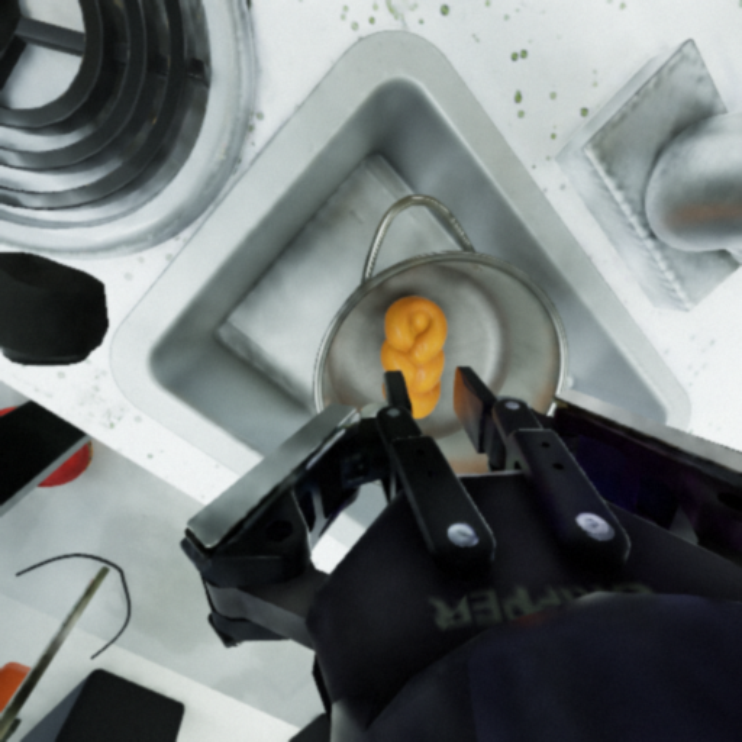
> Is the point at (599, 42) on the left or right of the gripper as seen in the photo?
right
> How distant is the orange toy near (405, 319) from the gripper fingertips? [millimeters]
58
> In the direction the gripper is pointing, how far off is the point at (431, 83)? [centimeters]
1.5
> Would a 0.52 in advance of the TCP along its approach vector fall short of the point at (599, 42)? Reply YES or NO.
YES
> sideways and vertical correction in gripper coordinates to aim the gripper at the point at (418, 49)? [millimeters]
left by 8, up by 127
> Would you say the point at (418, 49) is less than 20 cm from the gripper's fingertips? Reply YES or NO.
YES
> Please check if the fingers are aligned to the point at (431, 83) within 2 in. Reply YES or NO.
NO
